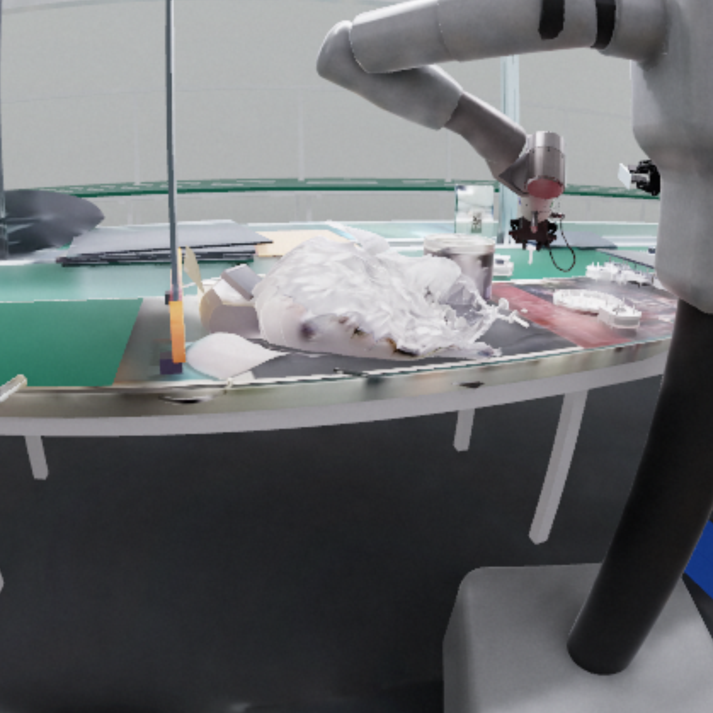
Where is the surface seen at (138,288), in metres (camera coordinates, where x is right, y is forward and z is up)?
(-0.421, 0.963, 0.127)

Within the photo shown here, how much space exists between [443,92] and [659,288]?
2.239ft

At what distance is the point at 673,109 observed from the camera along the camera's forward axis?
446 mm

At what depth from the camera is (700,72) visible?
394 mm

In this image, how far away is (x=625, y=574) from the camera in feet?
2.180

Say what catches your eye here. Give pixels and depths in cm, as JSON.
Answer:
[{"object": "dark gray board", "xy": [89, 244], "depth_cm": 122.8}]

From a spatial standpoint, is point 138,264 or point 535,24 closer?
point 535,24

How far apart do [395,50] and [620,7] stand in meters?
0.269

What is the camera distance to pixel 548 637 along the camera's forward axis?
80.8 centimetres

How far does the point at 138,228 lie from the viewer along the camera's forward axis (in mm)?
1485

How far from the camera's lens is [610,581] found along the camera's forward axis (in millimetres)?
692

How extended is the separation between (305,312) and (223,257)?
2.044 feet

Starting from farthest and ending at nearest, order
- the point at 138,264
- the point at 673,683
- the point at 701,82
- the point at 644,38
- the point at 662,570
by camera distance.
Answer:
1. the point at 138,264
2. the point at 673,683
3. the point at 662,570
4. the point at 644,38
5. the point at 701,82

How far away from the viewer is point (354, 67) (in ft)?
1.984

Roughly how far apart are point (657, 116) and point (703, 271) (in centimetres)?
17.1

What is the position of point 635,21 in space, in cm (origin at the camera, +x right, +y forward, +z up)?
(30.5, 42.0, 32.0)

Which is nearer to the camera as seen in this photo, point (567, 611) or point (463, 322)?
point (463, 322)

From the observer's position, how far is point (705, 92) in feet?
1.304
